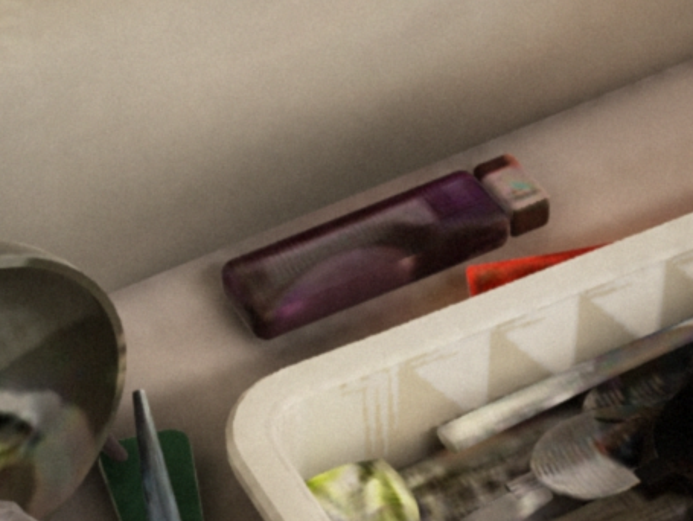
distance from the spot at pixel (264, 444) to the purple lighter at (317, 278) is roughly 90 mm
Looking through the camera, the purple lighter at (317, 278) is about 479 mm away.
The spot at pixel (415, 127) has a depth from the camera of 512 mm.
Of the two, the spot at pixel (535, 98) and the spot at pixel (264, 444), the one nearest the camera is the spot at pixel (264, 444).
